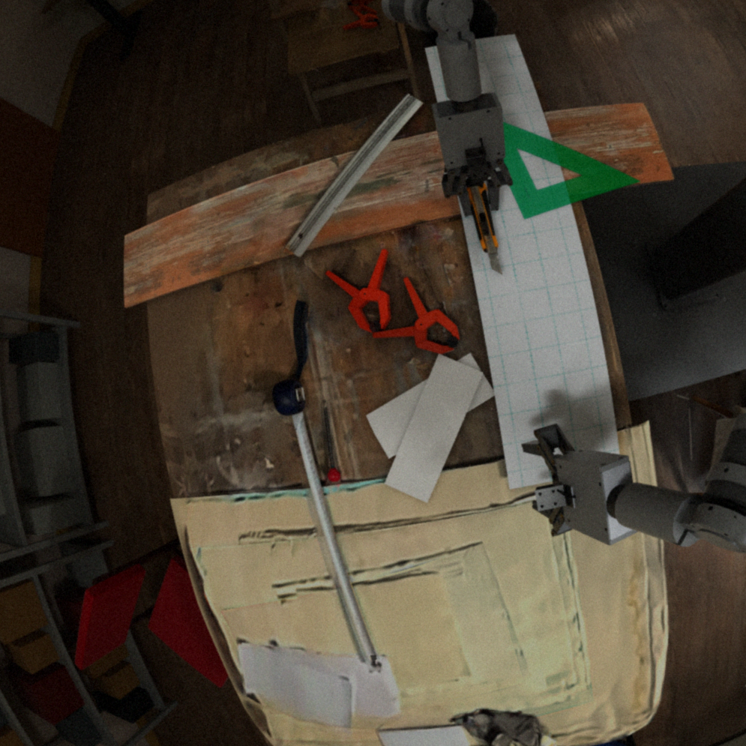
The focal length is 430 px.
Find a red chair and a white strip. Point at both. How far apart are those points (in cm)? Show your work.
Red chair: pixel (115, 598), depth: about 78.0 cm
White strip: pixel (414, 466), depth: about 71.1 cm
Gap in the image plane: about 97.0 cm
Depth gap = 78.0 - 71.1 = 6.9 cm
Total distance = sqrt(gap in the image plane^2 + depth gap^2) = sqrt(97.0^2 + 6.9^2) = 97.2 cm
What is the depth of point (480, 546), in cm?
68.6
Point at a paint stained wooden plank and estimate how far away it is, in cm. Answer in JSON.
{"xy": [163, 244], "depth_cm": 81.8}
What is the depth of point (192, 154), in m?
1.649
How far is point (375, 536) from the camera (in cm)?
70.9
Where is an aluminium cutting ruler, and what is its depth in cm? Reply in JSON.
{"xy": [395, 115], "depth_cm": 77.1}
